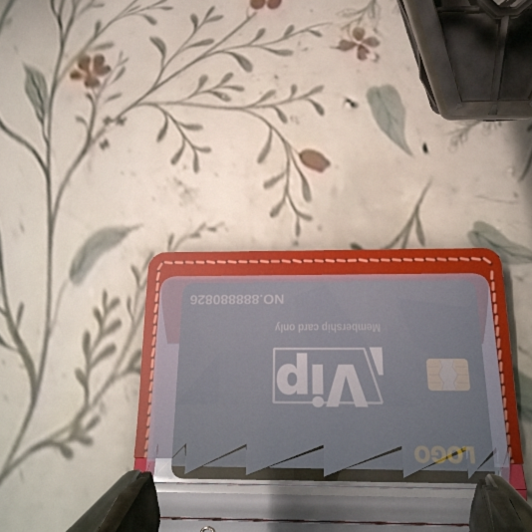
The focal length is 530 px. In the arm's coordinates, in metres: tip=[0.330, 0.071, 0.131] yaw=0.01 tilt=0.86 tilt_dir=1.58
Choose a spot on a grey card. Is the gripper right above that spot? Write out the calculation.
Grey card: at (427, 475)
Spot straight below the gripper: (314, 494)
Gap right in the picture ≈ 0.029 m
Gap up in the picture ≈ 0.006 m
Picture right, in the arm's axes = (cos(yaw), sin(yaw)) = (cos(0.01), sin(0.01)) = (1.000, 0.010)
Picture up, in the arm's axes = (-sin(yaw), cos(yaw)) = (-0.010, 1.000)
Move = gap right × picture right + gap up × picture up = 0.029 × (1.000, 0.010) + 0.006 × (-0.010, 1.000) = (0.029, 0.006) m
Goal = tip + move = (0.330, 0.071) + (0.029, 0.006) = (0.359, 0.077) m
Distance to move = √(0.029² + 0.006²) = 0.030 m
Lined up (within 0.02 m)? 0.030 ≥ 0.02, so no
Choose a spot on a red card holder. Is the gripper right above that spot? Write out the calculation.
Red card holder: at (331, 337)
Spot straight below the gripper: (314, 494)
Gap right in the picture ≈ 0.004 m
Gap up in the picture ≈ 0.041 m
Picture right, in the arm's axes = (cos(yaw), sin(yaw)) = (cos(0.01), sin(0.01)) = (1.000, 0.010)
Picture up, in the arm's axes = (-sin(yaw), cos(yaw)) = (-0.010, 1.000)
Move = gap right × picture right + gap up × picture up = 0.004 × (1.000, 0.010) + 0.041 × (-0.010, 1.000) = (0.004, 0.041) m
Goal = tip + move = (0.330, 0.071) + (0.004, 0.041) = (0.334, 0.112) m
Distance to move = √(0.004² + 0.041²) = 0.041 m
Lined up (within 0.02 m)? 0.041 ≥ 0.02, so no
